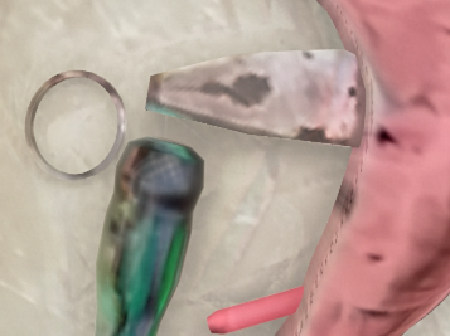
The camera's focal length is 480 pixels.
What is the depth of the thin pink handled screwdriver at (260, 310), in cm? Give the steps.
Actual span ≈ 3.7 cm
Opposite edges: (208, 325), (301, 299)
Apparent span = √((301 - 208)² + (325 - 299)²) = 97 px
Depth = focal length × actual span / apparent span = 480 × 3.7 / 97 = 18.3 cm
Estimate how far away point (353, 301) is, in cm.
15.5
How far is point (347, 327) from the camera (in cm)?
15.6
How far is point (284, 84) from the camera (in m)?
0.161
